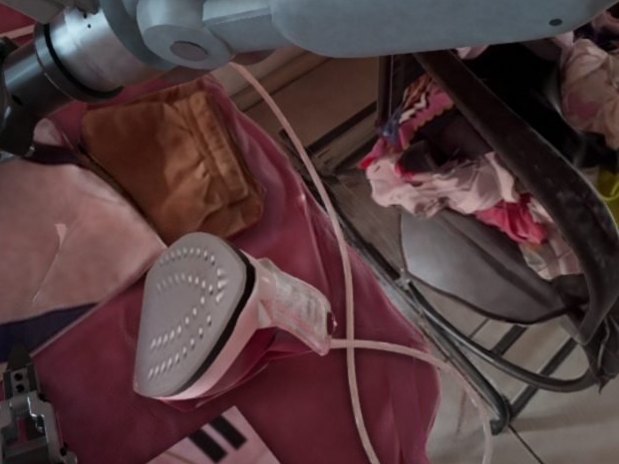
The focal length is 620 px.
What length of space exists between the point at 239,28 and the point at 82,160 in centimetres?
26.9

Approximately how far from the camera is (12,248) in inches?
19.92

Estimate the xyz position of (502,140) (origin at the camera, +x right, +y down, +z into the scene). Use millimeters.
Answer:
(224, -106, 729)

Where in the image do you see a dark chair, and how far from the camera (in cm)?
[436, 261], 98.9 cm

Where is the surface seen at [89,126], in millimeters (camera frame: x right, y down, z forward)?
(-196, -94, 554)

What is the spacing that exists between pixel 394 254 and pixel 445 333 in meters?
0.177

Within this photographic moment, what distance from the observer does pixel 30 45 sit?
1.377 feet

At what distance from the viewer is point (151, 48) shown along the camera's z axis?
0.374 metres

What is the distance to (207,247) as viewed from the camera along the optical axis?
366 millimetres

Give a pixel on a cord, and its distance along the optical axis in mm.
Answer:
(371, 454), 503 mm

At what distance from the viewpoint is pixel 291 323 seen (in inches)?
13.49

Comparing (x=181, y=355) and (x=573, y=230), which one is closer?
(x=181, y=355)

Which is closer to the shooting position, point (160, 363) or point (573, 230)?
point (160, 363)

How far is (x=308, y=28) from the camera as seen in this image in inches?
12.58

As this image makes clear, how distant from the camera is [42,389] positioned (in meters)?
0.468

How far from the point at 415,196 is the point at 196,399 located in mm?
540

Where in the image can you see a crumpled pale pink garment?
(478, 189)

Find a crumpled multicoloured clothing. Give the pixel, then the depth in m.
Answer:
[416,101], 0.850 m

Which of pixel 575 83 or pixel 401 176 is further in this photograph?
pixel 401 176

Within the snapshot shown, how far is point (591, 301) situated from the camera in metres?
0.755

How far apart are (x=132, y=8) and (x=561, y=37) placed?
1.984 ft
